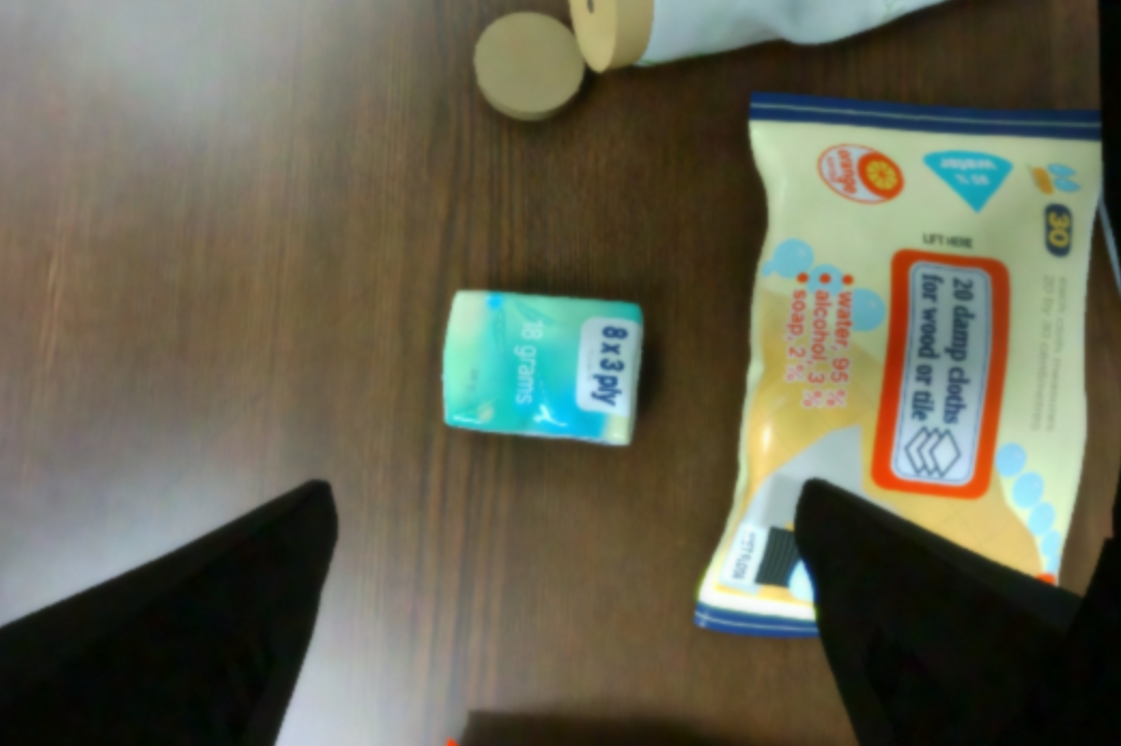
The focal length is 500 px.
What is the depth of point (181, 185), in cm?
22.4
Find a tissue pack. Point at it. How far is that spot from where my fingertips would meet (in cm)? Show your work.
Where the fingertips would meet: at (566, 510), depth ≈ 10.2 cm
Tissue pack: at (541, 360), depth ≈ 18.6 cm
Ahead = object depth − fingertip depth = 18.6 − 10.2 = 8.4 cm
Right of the fingertips ≈ -0.6 cm
Down from the fingertips ≈ -2.7 cm
Distance = √(ahead² + right² + down²) = √(8.4² + (-0.6)² + (-2.7)²) = 8.8 cm
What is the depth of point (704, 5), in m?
0.18
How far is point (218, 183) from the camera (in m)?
0.22
